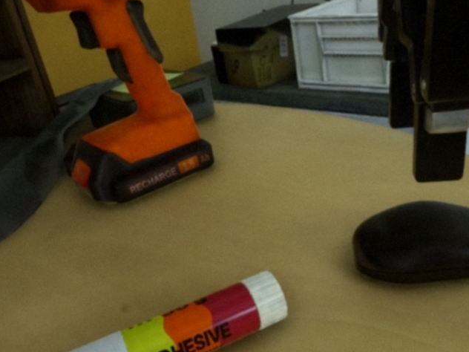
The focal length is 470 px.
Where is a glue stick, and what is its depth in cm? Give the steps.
Location: (176, 348)
Endpoints: (195, 300), (216, 349)
Size in the image = √((216 - 195)² + (349 - 300)²) = 53 px
True size ≈ 2.8 cm
Distance = focal length · true size / size in the image = 470 · 2.8 / 53 = 24.8 cm
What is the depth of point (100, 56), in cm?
160.4
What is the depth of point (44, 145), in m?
0.48
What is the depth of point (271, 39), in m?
1.20
